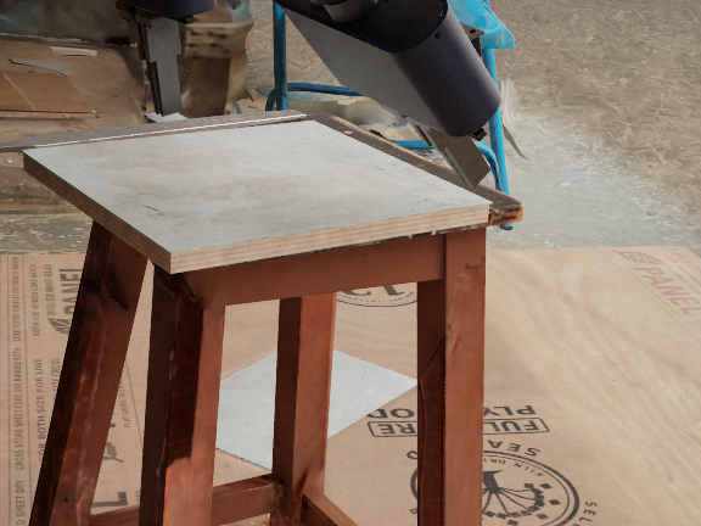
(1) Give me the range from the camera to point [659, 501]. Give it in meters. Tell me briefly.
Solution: Maybe 1.63 m.
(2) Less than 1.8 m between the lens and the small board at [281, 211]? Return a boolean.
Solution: true
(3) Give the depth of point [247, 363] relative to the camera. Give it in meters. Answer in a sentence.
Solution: It's about 1.90 m away.
